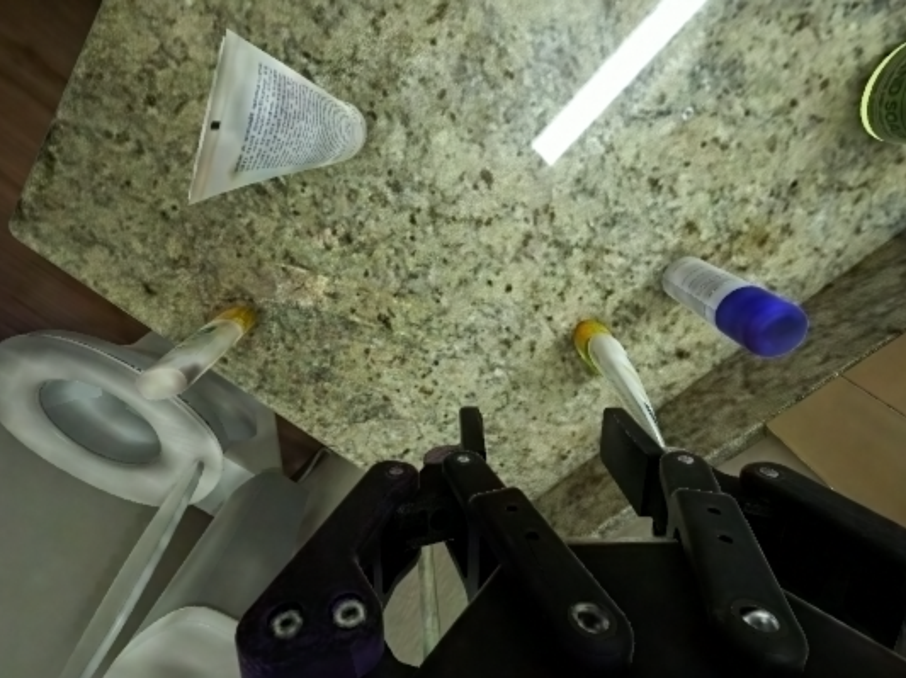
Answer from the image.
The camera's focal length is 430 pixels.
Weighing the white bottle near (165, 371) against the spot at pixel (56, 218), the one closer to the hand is the white bottle near (165, 371).
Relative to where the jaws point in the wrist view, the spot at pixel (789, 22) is 8.1 in up.
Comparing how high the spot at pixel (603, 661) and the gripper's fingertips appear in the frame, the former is lower.
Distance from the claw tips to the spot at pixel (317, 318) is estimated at 10.8 in.
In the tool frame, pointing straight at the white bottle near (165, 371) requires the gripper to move down.
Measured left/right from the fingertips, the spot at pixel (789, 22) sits 7.5 in to the right.
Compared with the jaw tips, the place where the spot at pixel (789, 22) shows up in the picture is higher.
